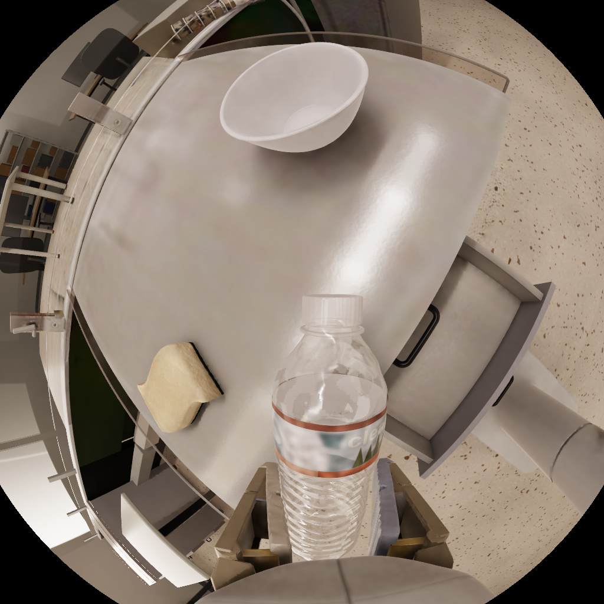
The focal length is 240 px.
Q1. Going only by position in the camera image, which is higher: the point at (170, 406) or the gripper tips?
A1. the point at (170, 406)

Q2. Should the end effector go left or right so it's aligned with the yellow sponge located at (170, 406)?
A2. left

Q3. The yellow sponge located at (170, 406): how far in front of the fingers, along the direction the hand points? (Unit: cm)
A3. 8.6 centimeters

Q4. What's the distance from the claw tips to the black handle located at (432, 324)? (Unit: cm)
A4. 22.6 centimeters

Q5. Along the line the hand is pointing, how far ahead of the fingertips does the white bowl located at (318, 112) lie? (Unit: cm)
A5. 2.8 centimeters

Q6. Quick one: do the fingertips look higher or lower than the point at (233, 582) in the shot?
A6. higher

